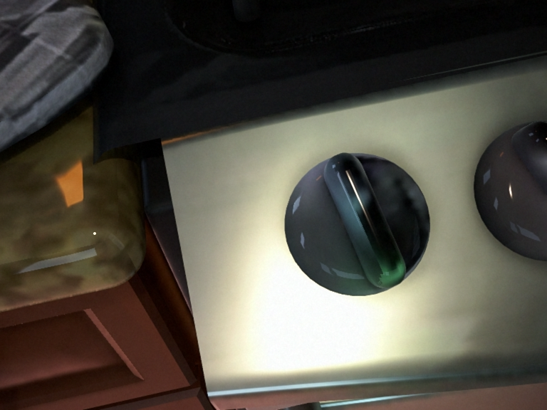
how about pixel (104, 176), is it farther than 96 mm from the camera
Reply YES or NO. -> YES
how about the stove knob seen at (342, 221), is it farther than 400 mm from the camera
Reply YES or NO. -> NO
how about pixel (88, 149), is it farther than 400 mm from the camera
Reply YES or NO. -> NO
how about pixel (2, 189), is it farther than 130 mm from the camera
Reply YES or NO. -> YES
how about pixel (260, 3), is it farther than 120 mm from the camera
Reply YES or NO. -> YES
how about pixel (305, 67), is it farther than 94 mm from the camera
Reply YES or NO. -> YES
